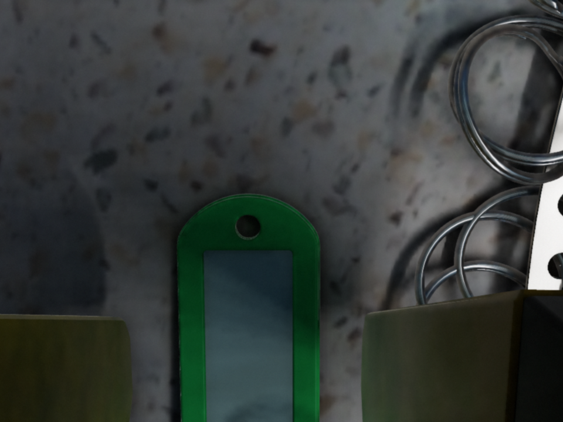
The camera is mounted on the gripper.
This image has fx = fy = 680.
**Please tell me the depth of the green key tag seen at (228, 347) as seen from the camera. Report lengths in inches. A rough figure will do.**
4 in.

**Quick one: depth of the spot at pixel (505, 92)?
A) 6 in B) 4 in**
B

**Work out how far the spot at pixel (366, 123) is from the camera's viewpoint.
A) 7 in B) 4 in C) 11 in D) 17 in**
B

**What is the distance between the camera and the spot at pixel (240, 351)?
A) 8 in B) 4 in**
B

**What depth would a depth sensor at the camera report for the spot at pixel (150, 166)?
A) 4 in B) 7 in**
A

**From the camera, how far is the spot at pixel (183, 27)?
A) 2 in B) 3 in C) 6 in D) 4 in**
D

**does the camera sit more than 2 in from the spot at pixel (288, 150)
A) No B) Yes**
B

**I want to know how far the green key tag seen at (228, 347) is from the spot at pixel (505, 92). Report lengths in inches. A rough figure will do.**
2 in.

